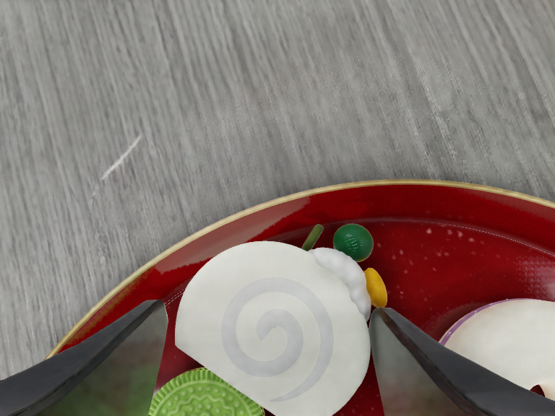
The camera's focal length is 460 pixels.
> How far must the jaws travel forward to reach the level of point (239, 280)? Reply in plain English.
Roughly 0.6 centimeters ahead of the tips.
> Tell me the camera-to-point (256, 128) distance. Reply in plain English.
About 19.7 centimeters.
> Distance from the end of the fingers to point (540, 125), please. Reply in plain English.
14.1 centimeters from the fingertips.
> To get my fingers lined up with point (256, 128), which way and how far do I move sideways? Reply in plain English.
For point (256, 128): 0.6 centimeters left.
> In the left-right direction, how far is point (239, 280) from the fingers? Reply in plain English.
I'd say 0.8 centimeters left.
